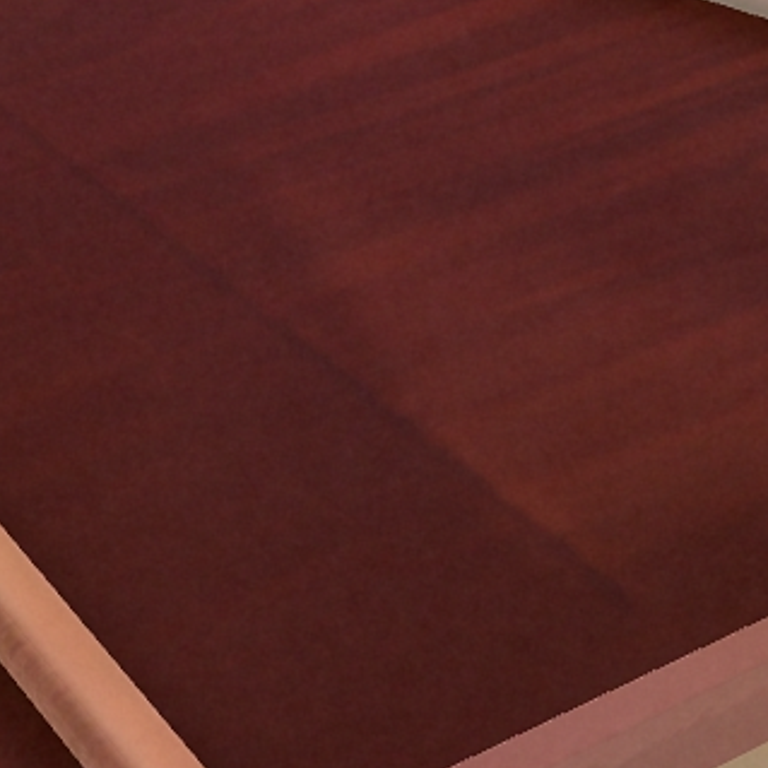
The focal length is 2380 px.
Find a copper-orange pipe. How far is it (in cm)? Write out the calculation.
Location: (49, 663)
Edge pixels: (21, 688), (88, 631)
Span in the image = √((88 − 21)² + (688 − 631)²) = 88 px
True span ≈ 1.5 cm
Distance = focal length × true span ÷ span in the image = 2380 × 1.5 ÷ 88 = 40.6 cm
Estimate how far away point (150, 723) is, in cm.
39.3
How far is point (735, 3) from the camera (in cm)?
61.5
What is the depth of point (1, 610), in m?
0.415
